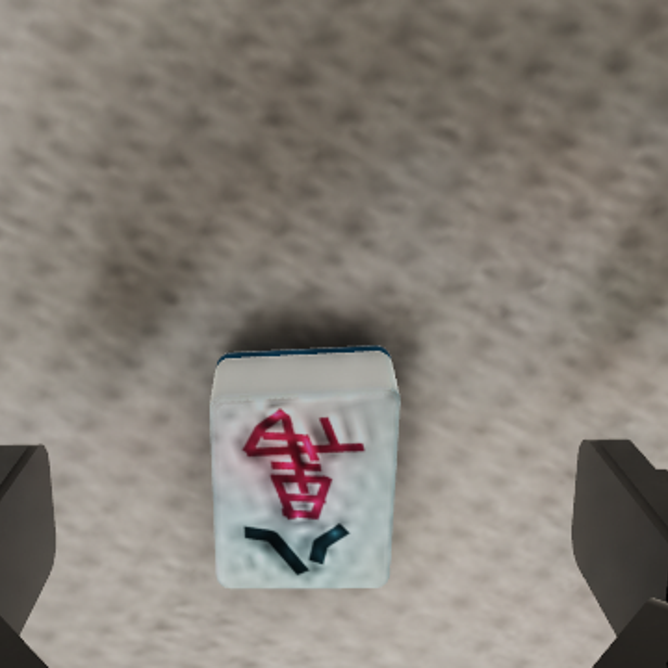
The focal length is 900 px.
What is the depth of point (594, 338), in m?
0.18
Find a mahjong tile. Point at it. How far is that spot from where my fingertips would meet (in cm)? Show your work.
Where the fingertips would meet: pixel (314, 479), depth ≈ 15.3 cm
Mahjong tile: pixel (303, 449), depth ≈ 16.2 cm
Forward = object depth - fingertip depth = 16.2 - 15.3 = 0.9 cm
Right of the fingertips ≈ -0.2 cm
Down from the fingertips ≈ -0.4 cm
Distance = √(forward² + right² + down²) = √(0.9² + (-0.2)² + (-0.4)²) = 1.0 cm
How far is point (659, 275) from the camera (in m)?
0.17
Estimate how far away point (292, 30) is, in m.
0.15
